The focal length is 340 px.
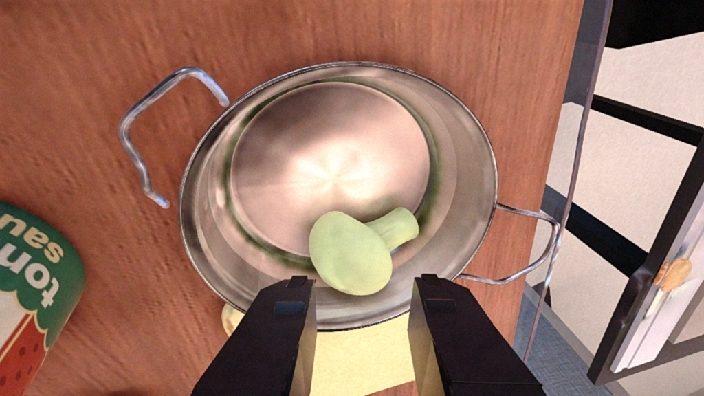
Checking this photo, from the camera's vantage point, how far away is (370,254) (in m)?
0.11

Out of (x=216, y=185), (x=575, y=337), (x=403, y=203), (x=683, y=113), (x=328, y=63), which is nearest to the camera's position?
(x=328, y=63)

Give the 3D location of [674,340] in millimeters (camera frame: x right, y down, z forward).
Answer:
(266, 118, 280)

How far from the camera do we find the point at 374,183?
13.6 cm

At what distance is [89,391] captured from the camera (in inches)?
6.38

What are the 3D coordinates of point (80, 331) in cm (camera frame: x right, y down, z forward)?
(-11.4, 5.6, 14.3)

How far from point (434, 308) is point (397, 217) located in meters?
0.06

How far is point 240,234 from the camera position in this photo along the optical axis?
0.427 feet

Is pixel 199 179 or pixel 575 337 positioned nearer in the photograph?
pixel 199 179

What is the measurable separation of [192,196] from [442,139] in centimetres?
8.7

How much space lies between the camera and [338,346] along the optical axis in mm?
172

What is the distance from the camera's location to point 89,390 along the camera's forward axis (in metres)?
0.16

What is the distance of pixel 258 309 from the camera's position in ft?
0.25

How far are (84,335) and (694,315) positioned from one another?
39.7 centimetres

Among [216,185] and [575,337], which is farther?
[575,337]

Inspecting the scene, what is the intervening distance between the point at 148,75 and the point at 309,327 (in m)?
0.09

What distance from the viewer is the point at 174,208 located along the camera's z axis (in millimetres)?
124
